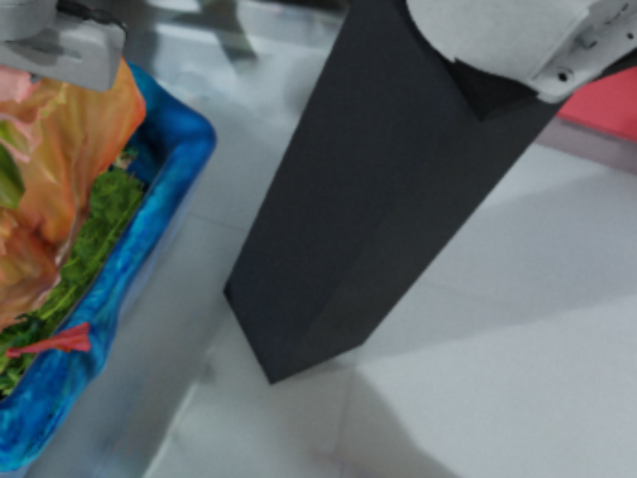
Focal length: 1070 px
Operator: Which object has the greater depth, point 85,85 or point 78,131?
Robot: Point 78,131.
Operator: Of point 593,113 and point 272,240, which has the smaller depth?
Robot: Point 272,240.
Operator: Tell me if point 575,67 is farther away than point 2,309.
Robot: No.
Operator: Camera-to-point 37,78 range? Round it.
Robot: 95 cm.
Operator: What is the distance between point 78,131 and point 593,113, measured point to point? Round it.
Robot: 77 cm.
